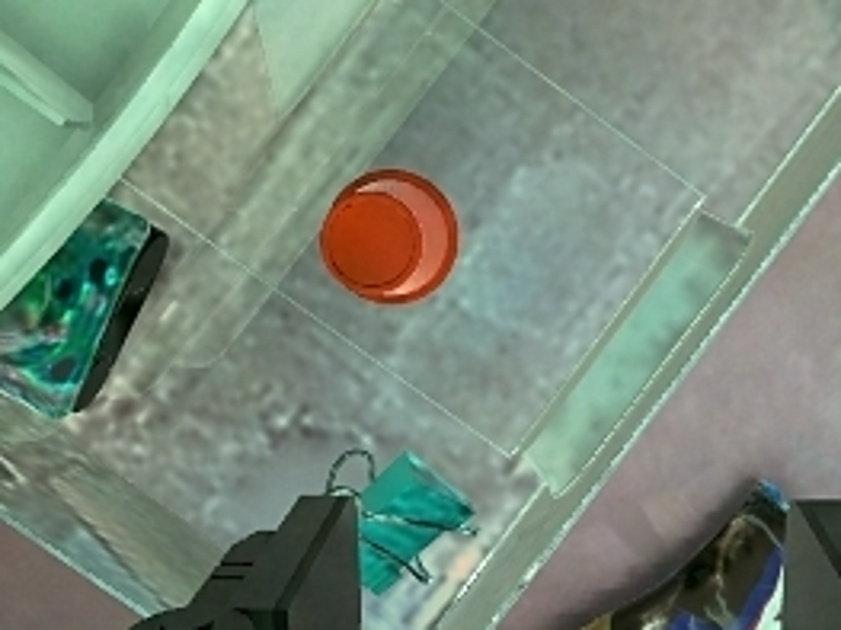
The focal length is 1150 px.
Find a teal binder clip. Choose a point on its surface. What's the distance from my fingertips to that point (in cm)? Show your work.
Where the fingertips would meet: pixel (570, 573), depth ≈ 15.2 cm
Teal binder clip: pixel (404, 500), depth ≈ 26.2 cm
Ahead = object depth - fingertip depth = 26.2 - 15.2 = 11.0 cm
Right of the fingertips ≈ -3.3 cm
Down from the fingertips ≈ 0.3 cm
Total distance = sqrt(ahead^2 + right^2 + down^2) = sqrt(11.0^2 + (-3.3)^2 + 0.3^2) = 11.5 cm
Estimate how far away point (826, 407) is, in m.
0.40
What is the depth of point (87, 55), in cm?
20.7
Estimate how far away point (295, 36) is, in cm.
26.3
